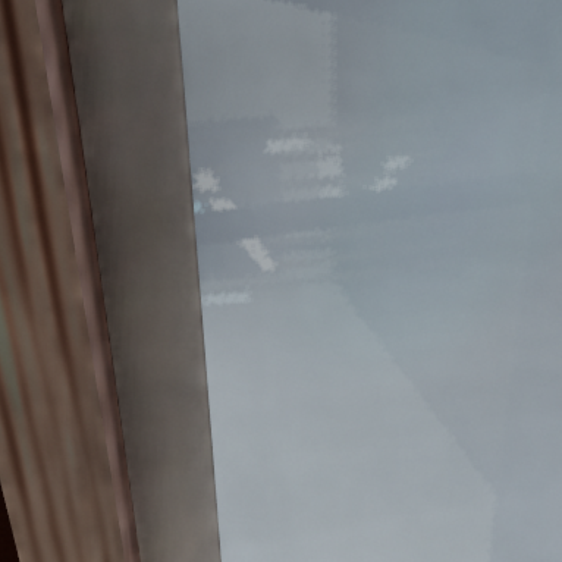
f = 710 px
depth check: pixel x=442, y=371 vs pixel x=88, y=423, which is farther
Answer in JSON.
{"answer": "pixel x=442, y=371"}

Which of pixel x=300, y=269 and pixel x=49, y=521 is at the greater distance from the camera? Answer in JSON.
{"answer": "pixel x=300, y=269"}

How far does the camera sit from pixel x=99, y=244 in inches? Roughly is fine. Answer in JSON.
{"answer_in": 5}

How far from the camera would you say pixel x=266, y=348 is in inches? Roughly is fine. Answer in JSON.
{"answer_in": 20}

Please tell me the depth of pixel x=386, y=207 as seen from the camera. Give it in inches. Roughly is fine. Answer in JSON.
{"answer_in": 19}

